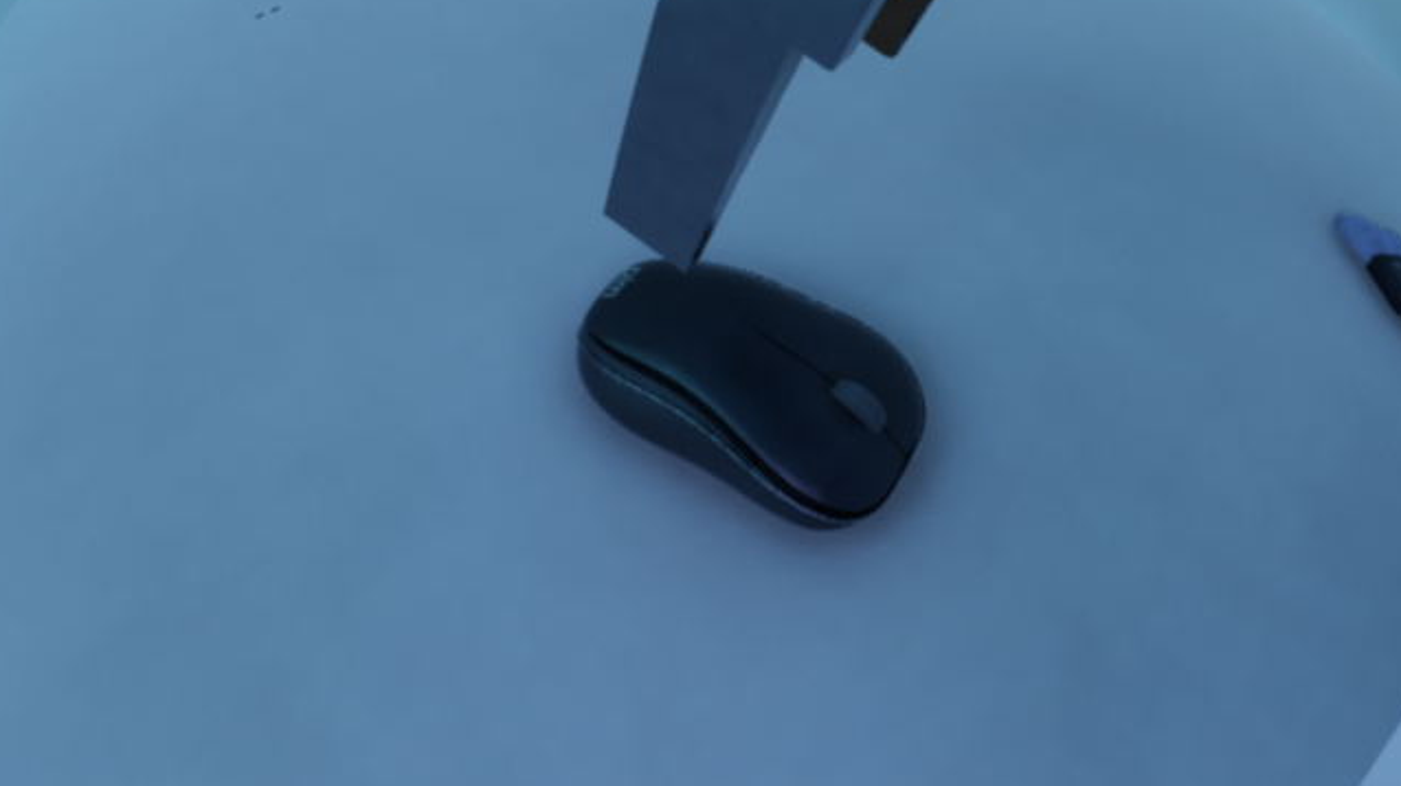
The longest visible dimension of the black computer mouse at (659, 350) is 9.4 cm.
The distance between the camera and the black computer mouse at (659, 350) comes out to 18.6 cm.
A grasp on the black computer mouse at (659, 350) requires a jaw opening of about 5.4 cm.
